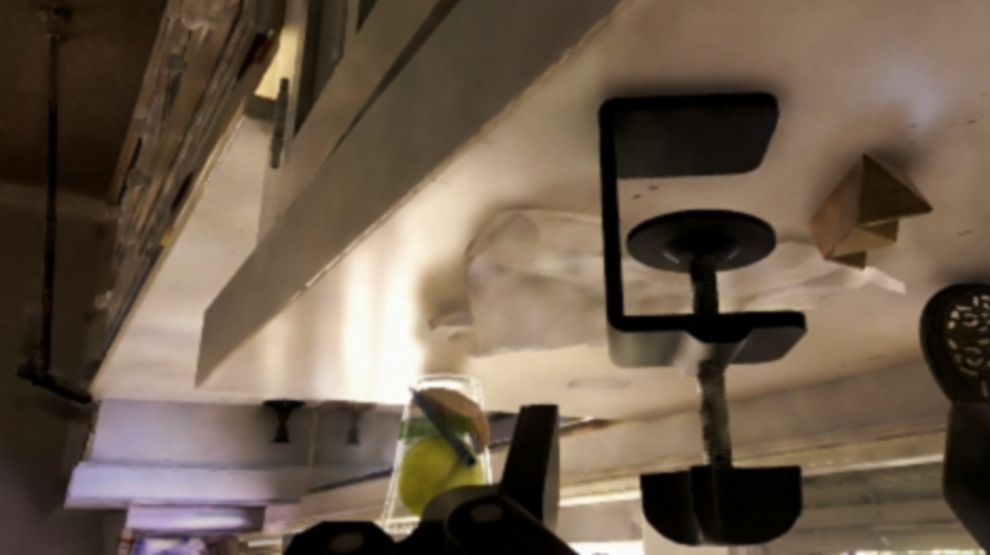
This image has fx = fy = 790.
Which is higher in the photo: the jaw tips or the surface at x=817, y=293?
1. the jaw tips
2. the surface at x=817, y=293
2
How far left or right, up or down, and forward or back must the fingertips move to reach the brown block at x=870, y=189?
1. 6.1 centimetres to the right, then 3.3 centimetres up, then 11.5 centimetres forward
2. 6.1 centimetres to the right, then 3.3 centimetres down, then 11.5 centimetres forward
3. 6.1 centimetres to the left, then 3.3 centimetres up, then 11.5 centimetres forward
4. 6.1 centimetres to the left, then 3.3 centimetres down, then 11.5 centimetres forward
1
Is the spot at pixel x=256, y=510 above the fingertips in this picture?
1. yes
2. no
2
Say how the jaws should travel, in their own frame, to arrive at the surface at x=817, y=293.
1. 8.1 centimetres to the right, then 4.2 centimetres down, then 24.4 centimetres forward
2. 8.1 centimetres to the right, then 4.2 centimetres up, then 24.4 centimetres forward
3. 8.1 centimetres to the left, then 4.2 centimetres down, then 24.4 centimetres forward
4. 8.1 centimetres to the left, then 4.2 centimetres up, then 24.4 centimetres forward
1
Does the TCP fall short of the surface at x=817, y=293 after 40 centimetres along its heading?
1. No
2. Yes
1
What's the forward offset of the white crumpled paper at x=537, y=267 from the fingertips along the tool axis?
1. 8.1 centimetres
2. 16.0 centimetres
2
